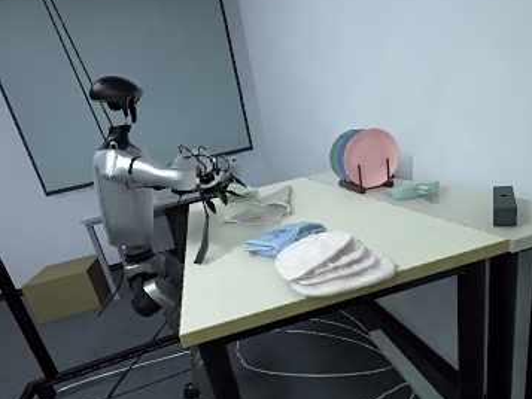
From the image, the width of the pink plate located at <380, 146> is estimated at 0.20 meters.
Judging from the image, the towel located at <324, 255> is about 0.19 meters long.
Seen from the camera, the carton located at <75, 280> lies at a depth of 2.47 meters.
The real-world distance between the grey beige towel located at <271, 207> and the carton located at <75, 280> is approximately 2.00 meters.
